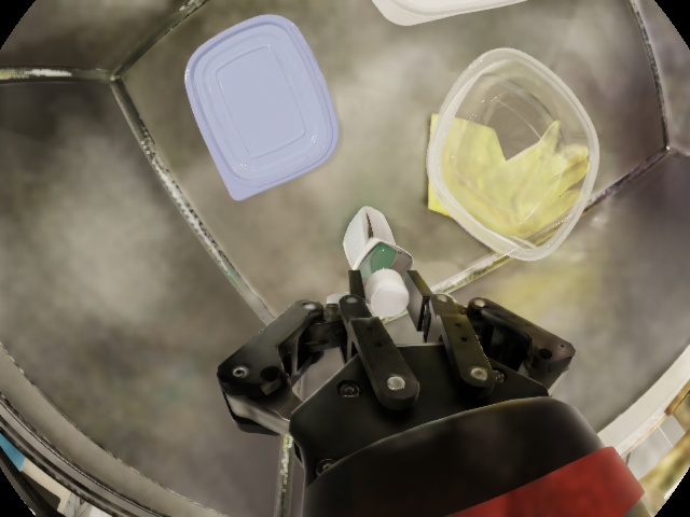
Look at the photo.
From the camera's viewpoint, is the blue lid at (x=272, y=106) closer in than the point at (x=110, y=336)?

No.

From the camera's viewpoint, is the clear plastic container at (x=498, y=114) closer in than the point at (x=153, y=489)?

No.

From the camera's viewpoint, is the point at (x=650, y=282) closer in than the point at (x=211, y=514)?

No.

